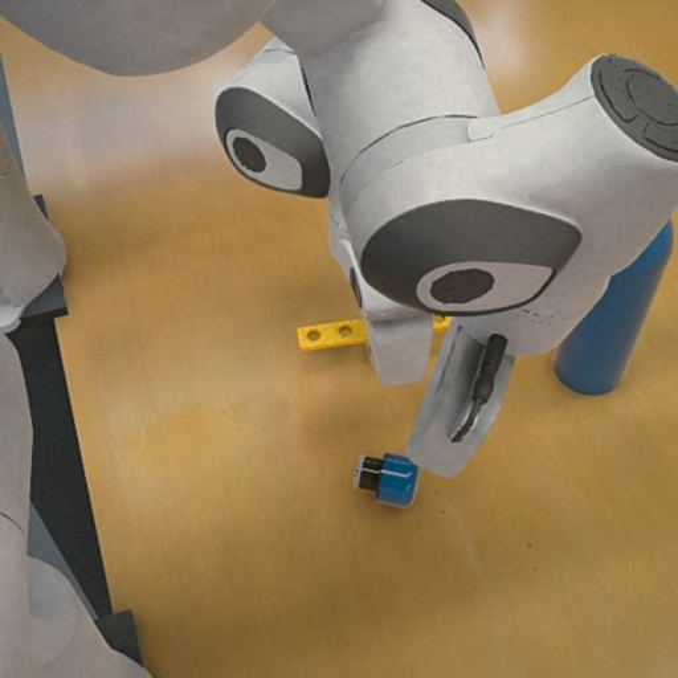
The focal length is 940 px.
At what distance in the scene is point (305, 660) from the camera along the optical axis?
0.738 meters

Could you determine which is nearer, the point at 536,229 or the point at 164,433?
the point at 536,229

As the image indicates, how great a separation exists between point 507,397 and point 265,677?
0.336 meters

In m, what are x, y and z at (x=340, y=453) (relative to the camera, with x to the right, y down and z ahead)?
(0.002, 0.103, 0.851)

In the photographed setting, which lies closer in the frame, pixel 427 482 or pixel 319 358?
pixel 427 482

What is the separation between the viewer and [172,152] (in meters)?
1.098

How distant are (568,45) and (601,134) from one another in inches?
33.07

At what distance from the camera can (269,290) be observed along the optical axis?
0.969 meters

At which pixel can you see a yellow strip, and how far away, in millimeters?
[359, 327], 881 millimeters

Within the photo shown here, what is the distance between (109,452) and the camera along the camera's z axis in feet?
2.804

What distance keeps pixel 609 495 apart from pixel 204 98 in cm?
67.8

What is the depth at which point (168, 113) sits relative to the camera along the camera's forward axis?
1141 mm

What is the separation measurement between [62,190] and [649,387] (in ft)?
2.176

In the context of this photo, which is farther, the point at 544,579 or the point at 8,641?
the point at 544,579

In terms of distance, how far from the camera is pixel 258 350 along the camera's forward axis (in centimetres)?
92.2

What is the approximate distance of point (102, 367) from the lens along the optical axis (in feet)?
2.993

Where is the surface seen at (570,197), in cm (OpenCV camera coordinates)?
(11.1, -6.8, 45.3)

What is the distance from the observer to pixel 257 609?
2.505 feet
